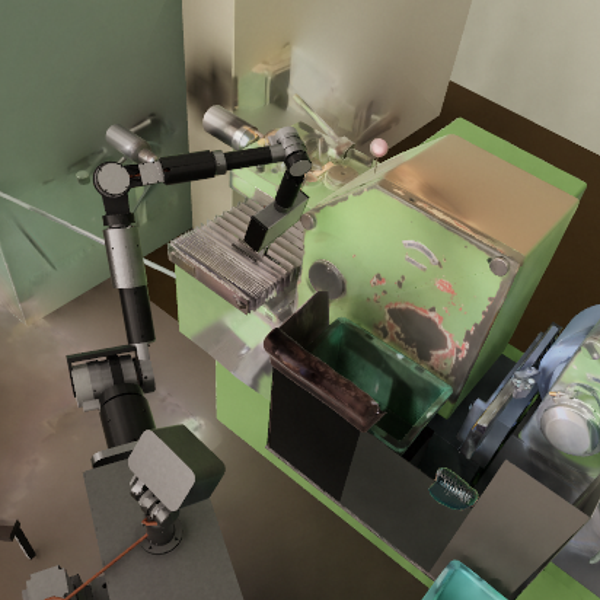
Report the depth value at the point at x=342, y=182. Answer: about 6 feet
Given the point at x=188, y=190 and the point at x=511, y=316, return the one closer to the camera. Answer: the point at x=511, y=316
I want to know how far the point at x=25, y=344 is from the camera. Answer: about 9 feet
